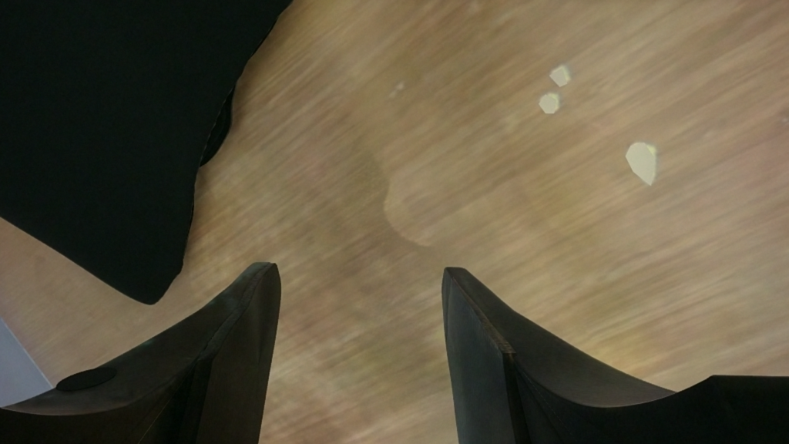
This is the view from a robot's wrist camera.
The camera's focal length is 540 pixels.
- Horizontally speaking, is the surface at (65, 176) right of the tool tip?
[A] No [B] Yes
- [A] No
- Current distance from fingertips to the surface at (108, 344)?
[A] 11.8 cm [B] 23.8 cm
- [B] 23.8 cm
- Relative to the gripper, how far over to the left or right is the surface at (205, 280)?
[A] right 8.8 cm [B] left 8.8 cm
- [B] left 8.8 cm
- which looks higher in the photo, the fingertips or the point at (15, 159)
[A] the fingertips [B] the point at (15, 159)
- [B] the point at (15, 159)
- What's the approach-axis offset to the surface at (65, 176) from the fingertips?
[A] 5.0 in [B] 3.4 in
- [B] 3.4 in
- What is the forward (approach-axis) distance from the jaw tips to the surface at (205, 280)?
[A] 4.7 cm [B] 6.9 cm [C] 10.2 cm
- [B] 6.9 cm
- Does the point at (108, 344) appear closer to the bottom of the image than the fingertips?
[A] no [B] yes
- [B] yes
